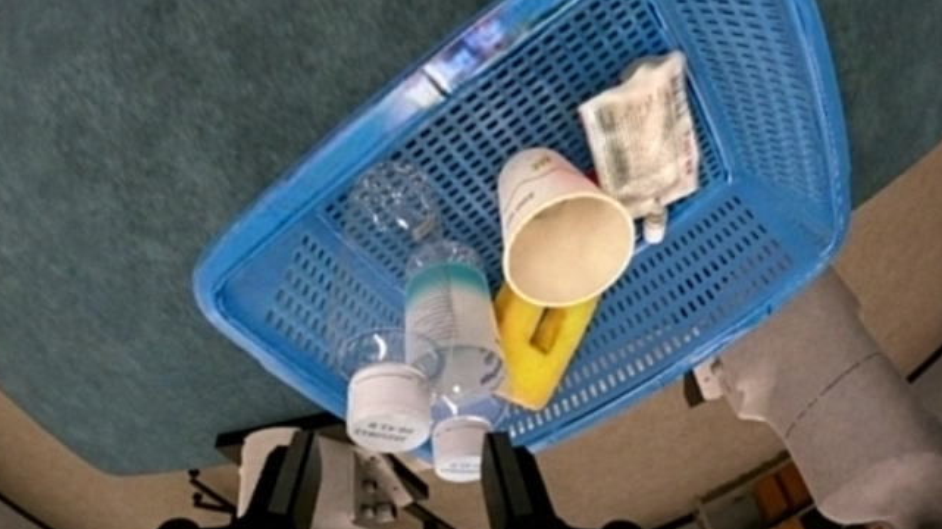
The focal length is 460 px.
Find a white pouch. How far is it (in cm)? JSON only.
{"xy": [647, 118], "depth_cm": 24.5}
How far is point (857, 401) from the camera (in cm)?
18.4
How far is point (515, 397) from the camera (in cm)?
28.5
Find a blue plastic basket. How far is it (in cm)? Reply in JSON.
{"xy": [504, 33], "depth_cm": 15.8}
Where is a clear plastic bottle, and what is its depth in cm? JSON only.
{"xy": [391, 219], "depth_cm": 22.1}
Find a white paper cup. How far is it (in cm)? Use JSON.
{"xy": [550, 232], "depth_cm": 29.1}
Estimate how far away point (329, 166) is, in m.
0.184
